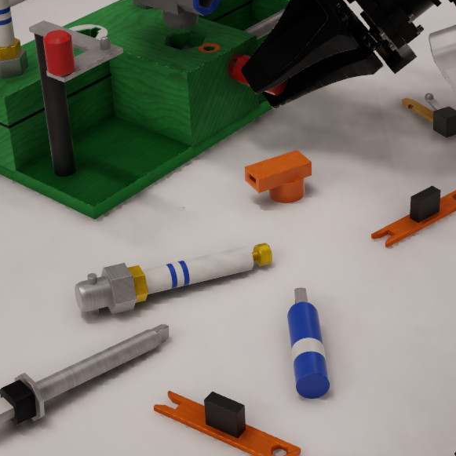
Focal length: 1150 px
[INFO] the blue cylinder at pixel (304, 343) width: 1.6 cm.
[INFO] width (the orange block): 3.8 cm.
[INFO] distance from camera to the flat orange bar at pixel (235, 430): 52.1 cm.
